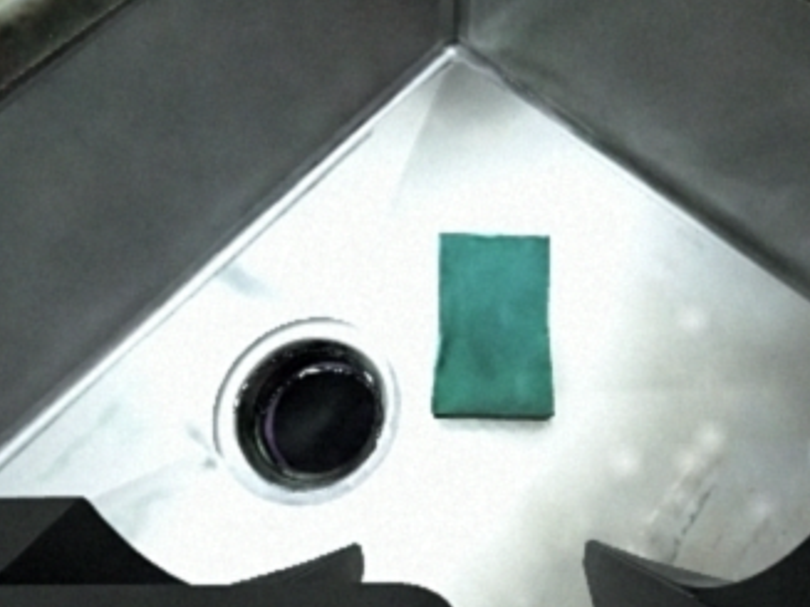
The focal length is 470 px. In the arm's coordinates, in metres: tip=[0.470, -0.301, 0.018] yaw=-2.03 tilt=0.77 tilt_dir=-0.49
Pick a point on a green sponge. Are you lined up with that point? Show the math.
Green sponge: at (496, 358)
Where the gripper would land, going straight down: (468, 526)
Gap right in the image ≈ 0.017 m
Gap up in the image ≈ 0.092 m
Image right, in the arm's axes = (cos(yaw), sin(yaw)) = (cos(-2.03), sin(-2.03)) = (-0.443, -0.896)
Image up, in the arm's axes = (-sin(yaw), cos(yaw)) = (0.896, -0.443)
Move = gap right · image right + gap up · image up = 0.017 · (-0.443, -0.896) + 0.092 · (0.896, -0.443) = (0.075, -0.056) m
Target = tip + move = (0.470, -0.301) + (0.075, -0.056) = (0.545, -0.357) m
Length of the move = √(0.075² + (-0.056)²) = 0.094 m
Lined up (within 0.02 m)? 0.094 ≥ 0.02, so no
